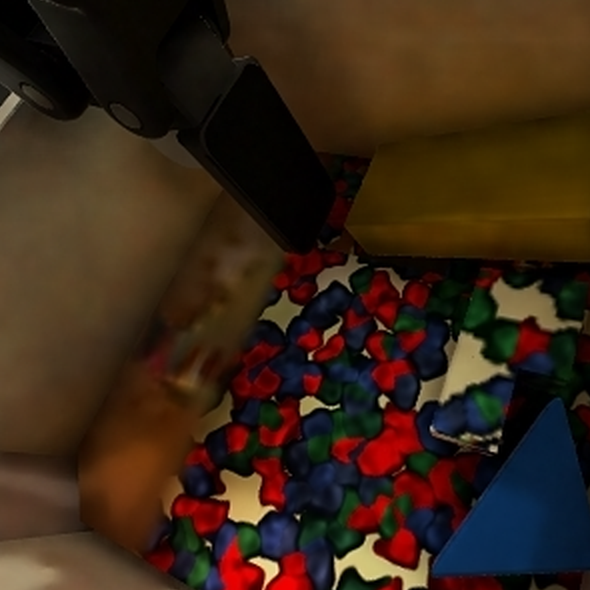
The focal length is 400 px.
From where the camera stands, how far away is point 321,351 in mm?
102

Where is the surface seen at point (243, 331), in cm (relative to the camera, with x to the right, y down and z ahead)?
(-1.1, 1.2, 11.4)

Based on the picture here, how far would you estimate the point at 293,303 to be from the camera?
4.39 inches

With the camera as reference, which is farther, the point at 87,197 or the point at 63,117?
the point at 87,197

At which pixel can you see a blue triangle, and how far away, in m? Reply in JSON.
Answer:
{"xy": [499, 541], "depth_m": 0.060}

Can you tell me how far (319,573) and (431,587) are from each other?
0.02 metres

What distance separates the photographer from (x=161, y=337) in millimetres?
123

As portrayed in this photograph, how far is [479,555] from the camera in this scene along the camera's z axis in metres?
0.06

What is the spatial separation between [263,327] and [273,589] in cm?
6.1

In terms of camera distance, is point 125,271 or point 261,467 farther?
point 125,271

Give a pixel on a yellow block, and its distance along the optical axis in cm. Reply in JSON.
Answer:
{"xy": [495, 207], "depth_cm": 8.0}

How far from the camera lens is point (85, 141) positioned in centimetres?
10.4

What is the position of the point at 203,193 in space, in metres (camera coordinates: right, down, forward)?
(-0.024, -0.029, 0.136)

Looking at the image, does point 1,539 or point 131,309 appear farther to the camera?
point 131,309

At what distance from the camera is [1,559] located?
8.5 cm

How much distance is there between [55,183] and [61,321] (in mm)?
31

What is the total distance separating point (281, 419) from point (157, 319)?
0.168 ft

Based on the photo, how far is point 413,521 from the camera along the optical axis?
76 mm

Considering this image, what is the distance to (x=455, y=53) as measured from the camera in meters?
0.08
